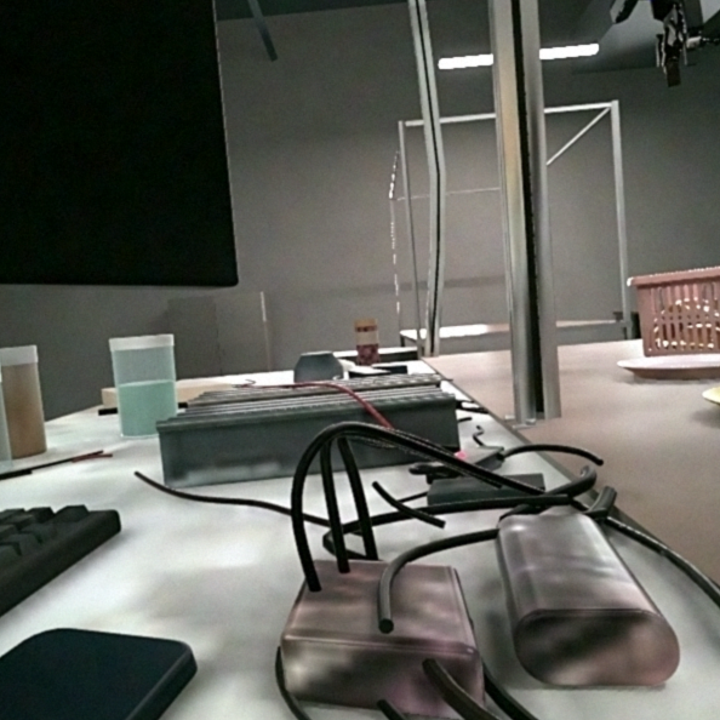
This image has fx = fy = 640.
From the viewpoint of this shot, is the small pink basket at (690, 286) under 2.7 m away? True or false?
Answer: true
From the viewpoint of this shot, is the tumbler at (153, 355) under 0.4 m away? True or false?
Answer: false
From the viewpoint of this shot, is the spot at pixel (176, 498) under 0.3 m away? True or false?
Answer: false
